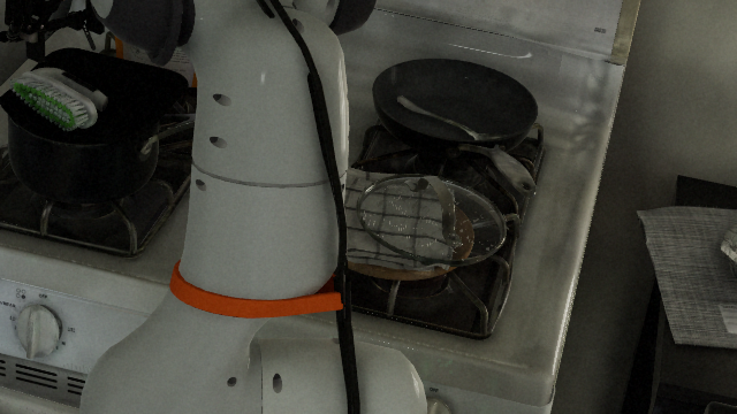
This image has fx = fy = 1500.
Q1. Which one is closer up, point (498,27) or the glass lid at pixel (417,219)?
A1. The glass lid at pixel (417,219)

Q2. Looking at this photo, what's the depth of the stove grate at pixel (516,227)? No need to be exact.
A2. 1.7 m

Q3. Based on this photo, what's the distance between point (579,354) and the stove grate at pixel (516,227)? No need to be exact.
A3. 0.8 m

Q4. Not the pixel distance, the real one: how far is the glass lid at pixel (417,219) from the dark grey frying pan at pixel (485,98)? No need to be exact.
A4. 0.3 m

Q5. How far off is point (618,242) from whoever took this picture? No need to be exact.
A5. 2.3 m

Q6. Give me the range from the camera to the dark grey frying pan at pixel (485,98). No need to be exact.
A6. 1.9 m

